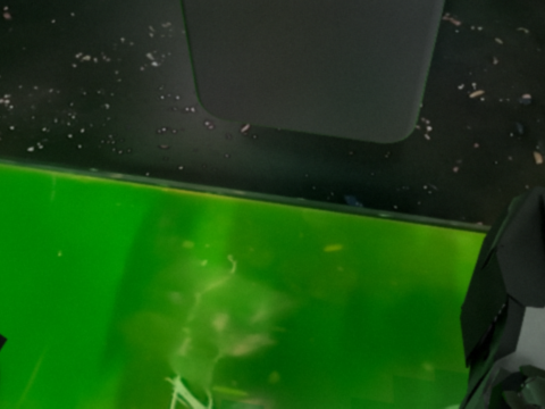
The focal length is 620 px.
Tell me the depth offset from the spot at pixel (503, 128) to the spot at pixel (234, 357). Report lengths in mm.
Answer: -110 mm
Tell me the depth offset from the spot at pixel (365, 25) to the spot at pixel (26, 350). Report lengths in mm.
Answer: 39 mm
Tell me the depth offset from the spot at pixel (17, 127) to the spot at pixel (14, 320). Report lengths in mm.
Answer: -77 mm
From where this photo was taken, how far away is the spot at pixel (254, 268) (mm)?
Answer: 254 mm
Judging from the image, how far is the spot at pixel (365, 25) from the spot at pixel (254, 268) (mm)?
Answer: 111 mm
